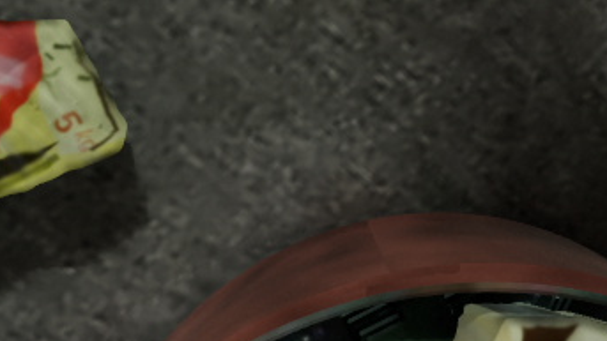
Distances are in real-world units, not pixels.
Between pixel 374,278 and pixel 32,129, the distance is 9.4 centimeters.
The camera is separated from pixel 416,225 by 21.4 centimeters.
From the look of it, pixel 374,278 is 16.5 centimeters from the camera.
Pixel 32,129 sits deeper in the scene than pixel 498,281, by 2.8 centimeters.
The straight-line distance between pixel 489,276 and pixel 416,225 is 5.4 centimeters.
